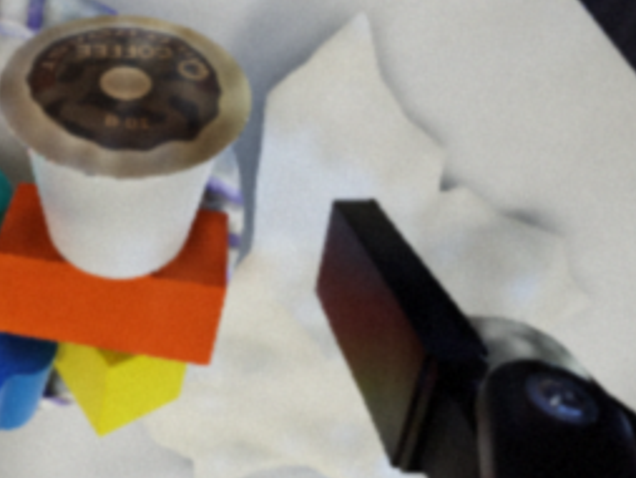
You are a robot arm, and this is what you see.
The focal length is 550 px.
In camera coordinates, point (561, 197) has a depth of 243 millimetres.
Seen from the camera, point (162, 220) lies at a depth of 110 millimetres.
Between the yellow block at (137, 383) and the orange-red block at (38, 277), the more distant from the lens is the yellow block.
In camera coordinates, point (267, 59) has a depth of 173 millimetres.
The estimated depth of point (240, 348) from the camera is 219 millimetres.
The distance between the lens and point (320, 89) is 169 millimetres.
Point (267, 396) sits 227 millimetres from the camera.
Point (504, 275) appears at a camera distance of 231 millimetres.
